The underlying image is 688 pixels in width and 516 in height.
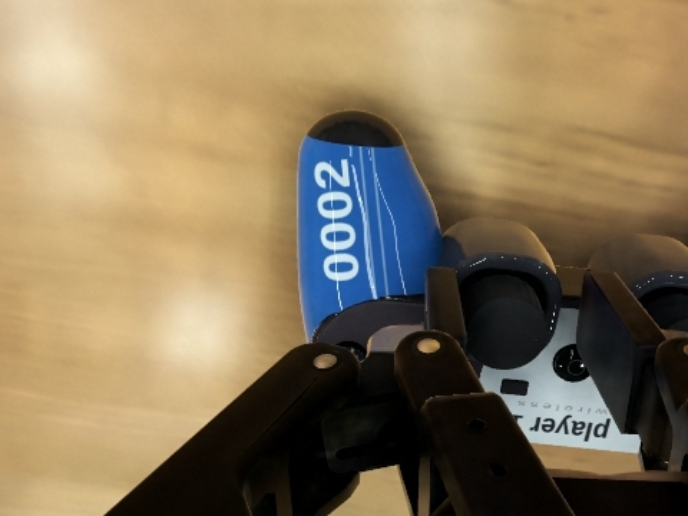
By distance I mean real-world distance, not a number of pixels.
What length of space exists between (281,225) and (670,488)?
140 millimetres

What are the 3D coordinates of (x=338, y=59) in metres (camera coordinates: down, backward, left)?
(-0.055, -0.187, 0.001)

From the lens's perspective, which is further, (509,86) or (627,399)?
(509,86)

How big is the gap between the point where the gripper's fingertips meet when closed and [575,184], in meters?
0.051

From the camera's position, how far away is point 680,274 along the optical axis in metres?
0.159

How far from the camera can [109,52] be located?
0.191m

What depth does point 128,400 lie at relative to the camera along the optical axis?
237mm

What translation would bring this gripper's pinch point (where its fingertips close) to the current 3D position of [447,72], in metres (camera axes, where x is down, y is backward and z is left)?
(-0.062, -0.020, 0.013)

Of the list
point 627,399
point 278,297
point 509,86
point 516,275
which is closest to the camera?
point 627,399

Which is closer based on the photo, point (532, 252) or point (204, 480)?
point (204, 480)

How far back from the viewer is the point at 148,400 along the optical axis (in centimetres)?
23.7

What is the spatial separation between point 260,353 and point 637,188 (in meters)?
0.129

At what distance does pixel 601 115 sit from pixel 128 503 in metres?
0.159

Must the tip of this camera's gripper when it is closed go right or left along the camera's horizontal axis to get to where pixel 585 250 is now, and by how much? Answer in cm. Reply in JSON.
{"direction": "right", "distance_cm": 3.2}

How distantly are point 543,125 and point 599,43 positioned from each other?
0.026m

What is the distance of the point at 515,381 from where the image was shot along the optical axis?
0.174 meters

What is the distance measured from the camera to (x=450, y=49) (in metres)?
0.183

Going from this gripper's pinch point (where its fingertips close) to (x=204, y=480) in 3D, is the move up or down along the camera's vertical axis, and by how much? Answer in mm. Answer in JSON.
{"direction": "down", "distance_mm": 18}

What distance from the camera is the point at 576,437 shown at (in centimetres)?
18.0

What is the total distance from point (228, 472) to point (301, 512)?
0.095 ft

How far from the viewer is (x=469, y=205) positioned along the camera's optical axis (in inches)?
7.89

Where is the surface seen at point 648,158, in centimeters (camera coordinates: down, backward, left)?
(-2.9, -19.0, -8.8)

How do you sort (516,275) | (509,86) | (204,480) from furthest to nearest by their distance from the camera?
1. (509,86)
2. (516,275)
3. (204,480)

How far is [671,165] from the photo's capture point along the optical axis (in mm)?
191

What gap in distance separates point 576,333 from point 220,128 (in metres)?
0.114

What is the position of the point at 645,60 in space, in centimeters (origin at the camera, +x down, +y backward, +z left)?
(-5.4, -18.0, -8.2)
